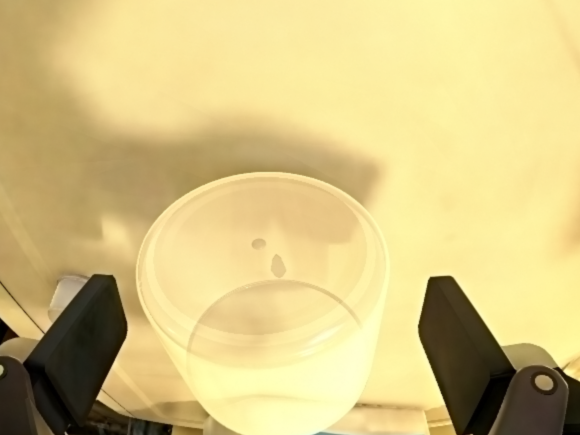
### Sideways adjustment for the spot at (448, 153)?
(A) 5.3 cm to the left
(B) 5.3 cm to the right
B

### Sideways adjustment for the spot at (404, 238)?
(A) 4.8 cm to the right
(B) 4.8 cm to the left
A

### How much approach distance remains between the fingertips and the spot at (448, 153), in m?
0.011 m

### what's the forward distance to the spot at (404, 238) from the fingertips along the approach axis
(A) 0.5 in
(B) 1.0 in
B

